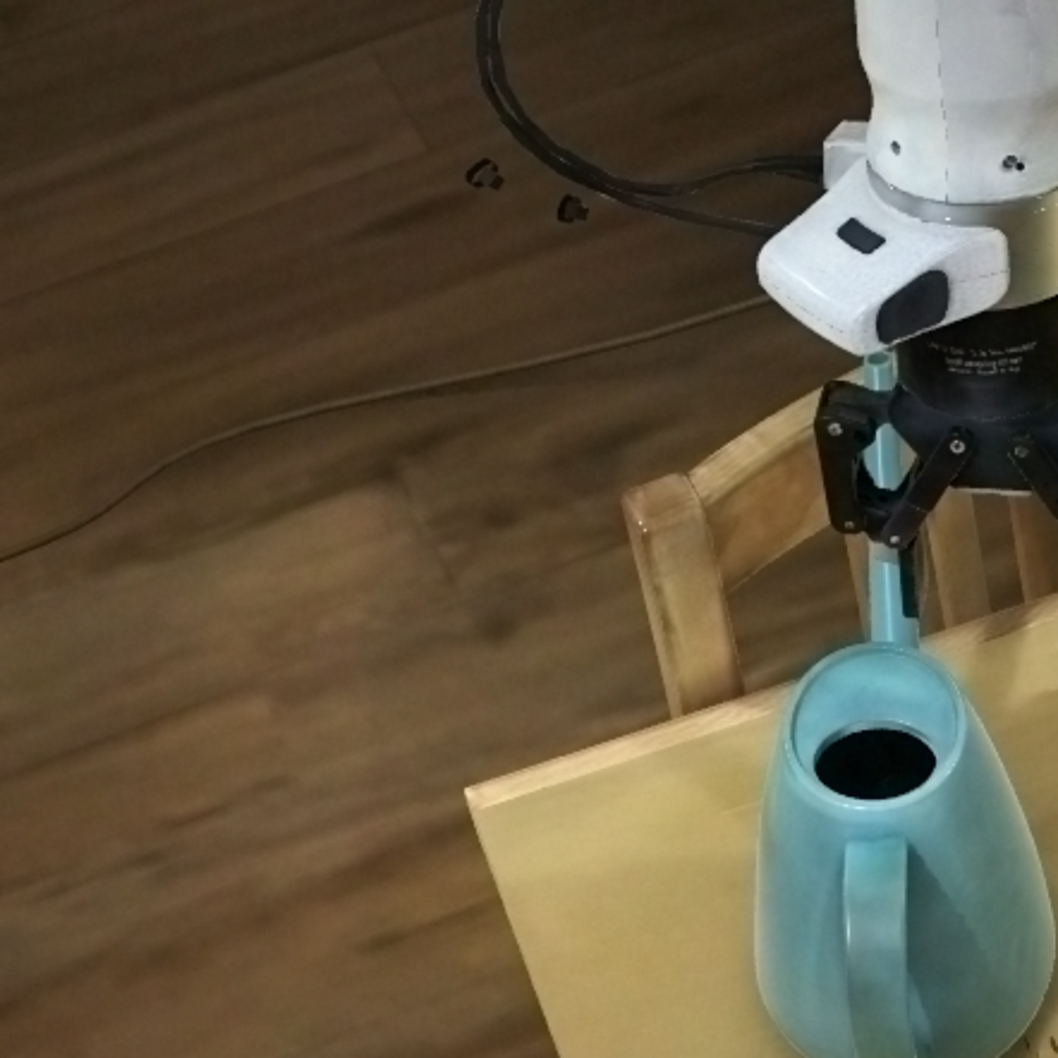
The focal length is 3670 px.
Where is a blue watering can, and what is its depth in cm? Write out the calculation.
Position in the image: (848, 865)
Opposite edges: (759, 813), (1023, 813)
Span in the image = 1023 - 759 = 264 px
True span ≈ 11.6 cm
Distance from the camera = focal length · true span / span in the image = 3670 · 11.6 / 264 = 161.3 cm
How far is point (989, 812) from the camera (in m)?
1.565
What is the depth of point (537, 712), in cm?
281.0
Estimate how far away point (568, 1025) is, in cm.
167.9
